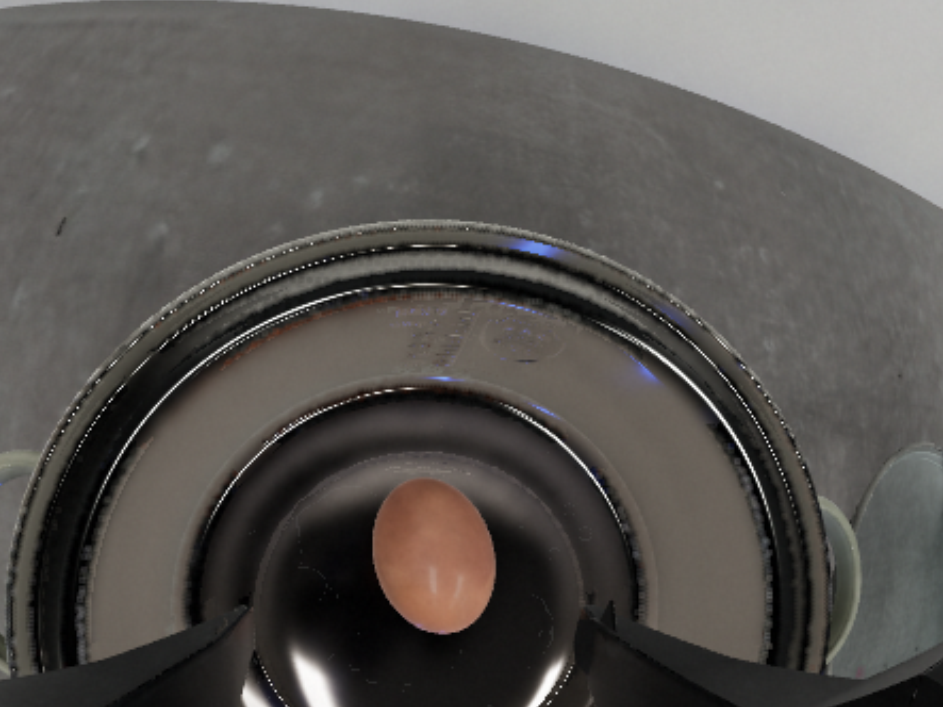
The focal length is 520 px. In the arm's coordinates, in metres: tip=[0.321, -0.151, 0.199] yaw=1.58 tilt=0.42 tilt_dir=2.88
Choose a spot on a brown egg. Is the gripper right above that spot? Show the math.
Brown egg: pixel (454, 569)
Going straight down, the gripper lands at: (383, 597)
Offset right in the image ≈ 0.020 m
Offset up in the image ≈ 0.013 m
Image right, in the arm's axes = (cos(yaw), sin(yaw)) = (cos(1.58), sin(1.58)) = (-0.009, 1.000)
Image up, in the arm's axes = (-sin(yaw), cos(yaw)) = (-1.000, -0.009)
Move = offset right * image right + offset up * image up = 0.020 * (-0.009, 1.000) + 0.013 * (-1.000, -0.009) = (-0.013, 0.020) m
Goal = tip + move = (0.321, -0.151) + (-0.013, 0.020) = (0.308, -0.131) m
Distance to move = sqrt((-0.013)^2 + 0.020^2) = 0.024 m
Lined up (within 0.02 m)? 0.024 >= 0.02, so no
